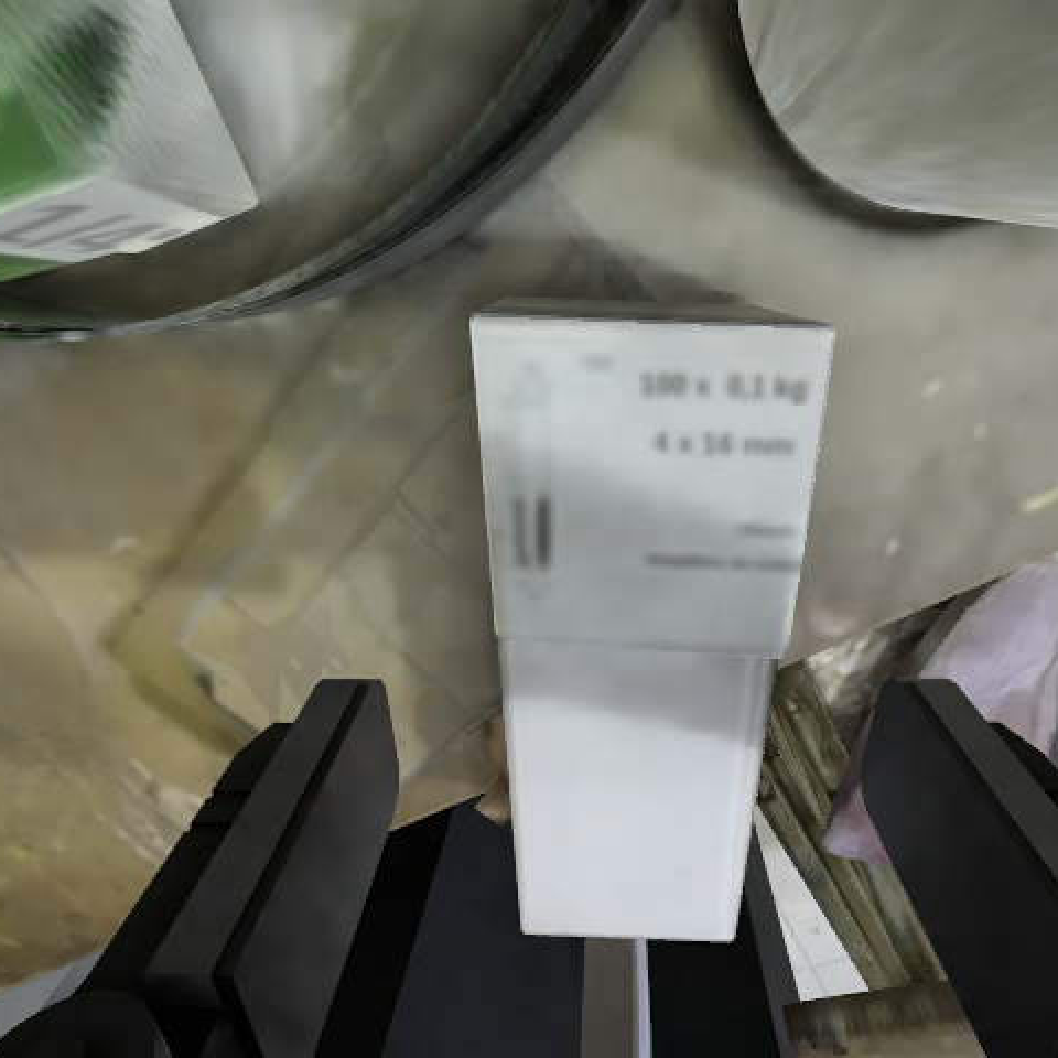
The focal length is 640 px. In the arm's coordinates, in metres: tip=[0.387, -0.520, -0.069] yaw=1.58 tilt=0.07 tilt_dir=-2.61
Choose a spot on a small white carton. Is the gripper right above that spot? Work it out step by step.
Small white carton: at (624, 415)
Spot straight below the gripper: (630, 706)
Offset right in the image ≈ -0.002 m
Offset up in the image ≈ 0.042 m
Image right, in the arm's axes = (cos(yaw), sin(yaw)) = (cos(1.58), sin(1.58)) = (-0.009, 1.000)
Image up, in the arm's axes = (-sin(yaw), cos(yaw)) = (-1.000, -0.009)
Move = offset right × image right + offset up × image up = -0.002 × (-0.009, 1.000) + 0.042 × (-1.000, -0.009) = (-0.042, -0.002) m
Goal = tip + move = (0.387, -0.520) + (-0.042, -0.002) = (0.345, -0.522) m
Distance to move = √((-0.042)² + (-0.002)²) = 0.042 m
Lined up (within 0.02 m)? 0.042 ≥ 0.02, so no
